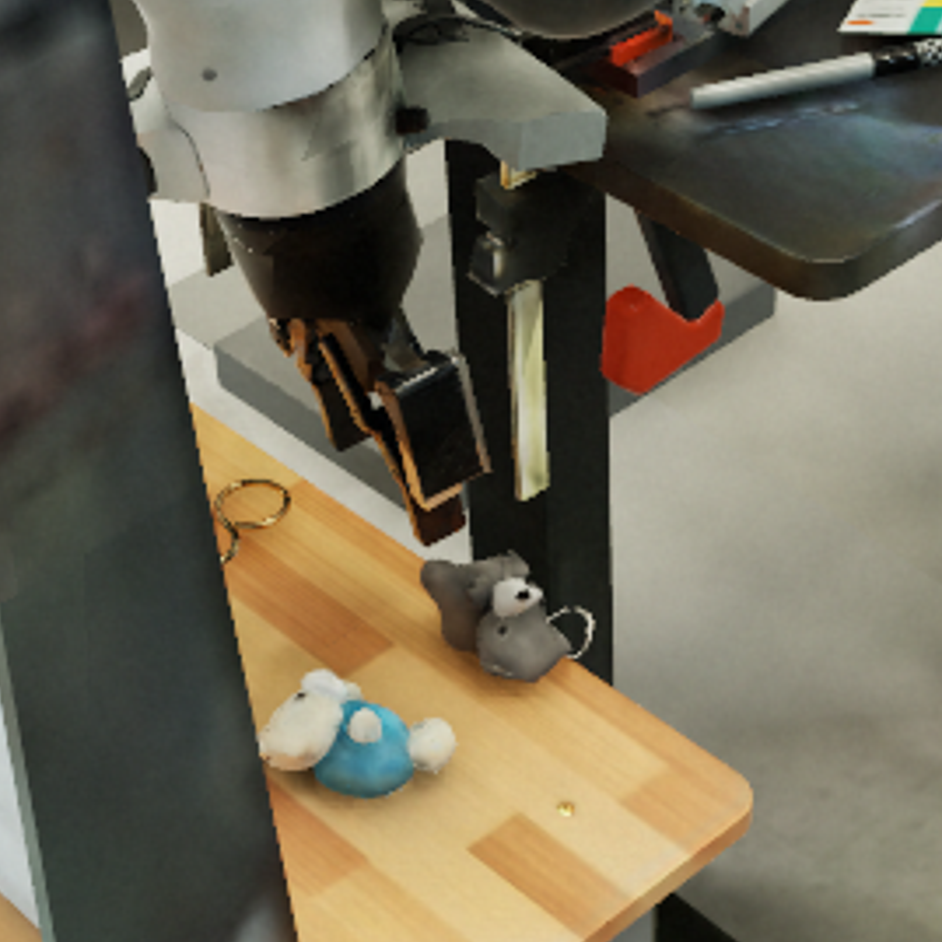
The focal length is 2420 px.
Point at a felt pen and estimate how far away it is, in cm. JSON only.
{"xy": [821, 71], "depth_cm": 110.5}
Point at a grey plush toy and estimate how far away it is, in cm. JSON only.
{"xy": [502, 607], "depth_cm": 101.6}
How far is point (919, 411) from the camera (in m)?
2.07
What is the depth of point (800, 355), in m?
2.14
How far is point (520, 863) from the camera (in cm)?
95.6
